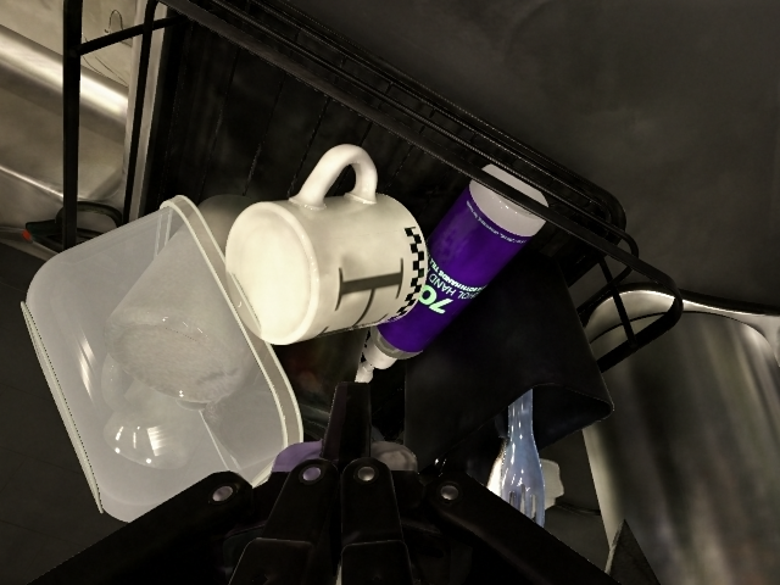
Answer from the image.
With depth held fixed, what translation aligns the gripper with the spot at x=315, y=57? Answer in a sentence.
=> In the wrist camera view, aligning the jaws with the spot at x=315, y=57 takes a move of 2.3 centimetres to the left and 10.9 centimetres up.
With depth held fixed, what translation aligns the gripper with the black dish rack at pixel x=602, y=244? Answer in a sentence.
=> In the wrist camera view, aligning the jaws with the black dish rack at pixel x=602, y=244 takes a move of 10.9 centimetres to the right and 3.0 centimetres up.
With depth held fixed, what translation aligns the gripper with the white mug at pixel x=304, y=249? Answer in a sentence.
=> In the wrist camera view, aligning the jaws with the white mug at pixel x=304, y=249 takes a move of 2.8 centimetres to the left and 2.7 centimetres up.
With depth held fixed, what translation aligns the gripper with the utensils? Answer in a sentence.
=> In the wrist camera view, aligning the jaws with the utensils takes a move of 9.4 centimetres to the right and 10.7 centimetres down.
With depth held fixed, what translation aligns the gripper with the spot at x=300, y=14? Answer in a sentence.
=> In the wrist camera view, aligning the jaws with the spot at x=300, y=14 takes a move of 3.4 centimetres to the left and 13.2 centimetres up.
